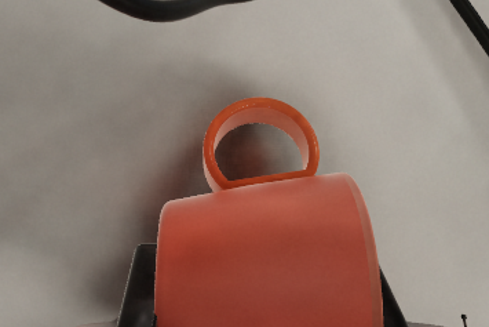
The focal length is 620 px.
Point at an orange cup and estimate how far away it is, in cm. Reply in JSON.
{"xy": [287, 311], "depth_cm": 11.0}
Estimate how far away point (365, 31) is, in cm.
16.3
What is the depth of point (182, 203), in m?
0.131
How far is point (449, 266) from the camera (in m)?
0.177
